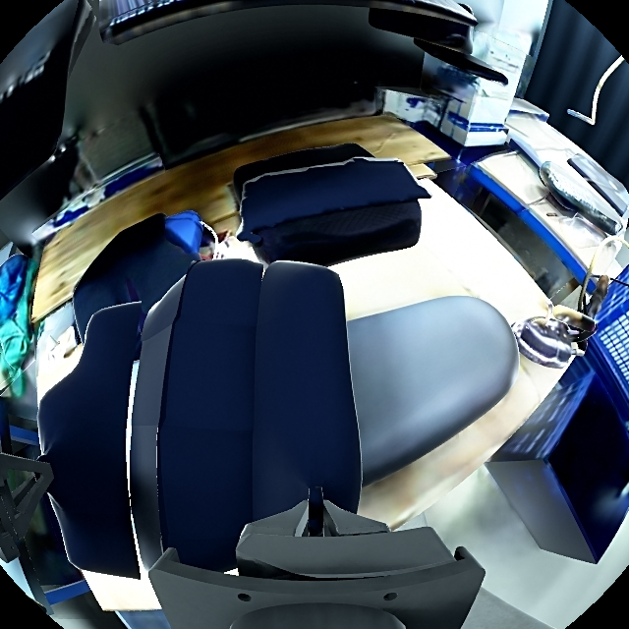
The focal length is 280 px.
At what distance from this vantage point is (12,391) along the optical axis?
507 mm

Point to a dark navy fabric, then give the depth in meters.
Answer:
(271, 202), 0.575 meters

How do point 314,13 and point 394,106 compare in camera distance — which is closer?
point 314,13

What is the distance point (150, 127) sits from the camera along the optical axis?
2.208 ft

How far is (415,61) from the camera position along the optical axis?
827mm

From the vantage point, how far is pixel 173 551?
57mm

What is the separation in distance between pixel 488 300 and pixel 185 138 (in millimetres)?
1069

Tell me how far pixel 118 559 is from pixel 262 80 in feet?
4.02

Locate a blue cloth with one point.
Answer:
(181, 234)

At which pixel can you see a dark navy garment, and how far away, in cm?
(256, 428), 22.1 cm

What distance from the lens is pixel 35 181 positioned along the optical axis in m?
0.53

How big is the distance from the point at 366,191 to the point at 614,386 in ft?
4.47

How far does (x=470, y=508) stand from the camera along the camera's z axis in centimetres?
86.9

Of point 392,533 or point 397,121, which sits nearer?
point 392,533

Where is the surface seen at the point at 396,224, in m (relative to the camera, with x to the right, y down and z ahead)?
(0.174, -0.190, 0.548)

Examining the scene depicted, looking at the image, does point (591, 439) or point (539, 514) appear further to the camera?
point (591, 439)

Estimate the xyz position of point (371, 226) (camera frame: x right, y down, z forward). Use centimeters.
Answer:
(11.6, -18.1, 54.3)

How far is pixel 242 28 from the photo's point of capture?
520mm

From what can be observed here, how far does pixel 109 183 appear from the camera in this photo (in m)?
0.71

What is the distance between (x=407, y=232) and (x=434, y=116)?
2.969 feet
